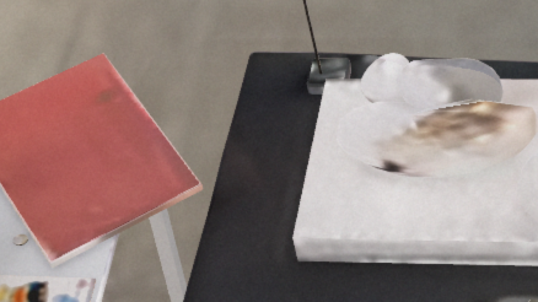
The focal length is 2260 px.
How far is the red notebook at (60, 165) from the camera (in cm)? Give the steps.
Real size: about 26.4 cm
Edge pixels: (5, 194), (152, 117)
Apparent size = sqrt((152 - 5)^2 + (194 - 117)^2) = 166 px
Depth = focal length * real size / apparent size = 2260 * 26.4 / 166 = 359.4 cm
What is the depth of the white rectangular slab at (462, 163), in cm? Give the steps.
Real size: about 30.8 cm
Edge pixels: (456, 263), (470, 58)
Apparent size = sqrt((470 - 456)^2 + (263 - 58)^2) = 205 px
Depth = focal length * real size / apparent size = 2260 * 30.8 / 205 = 339.6 cm
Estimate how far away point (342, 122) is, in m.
3.42
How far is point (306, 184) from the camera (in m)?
3.43
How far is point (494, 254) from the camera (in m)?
3.31
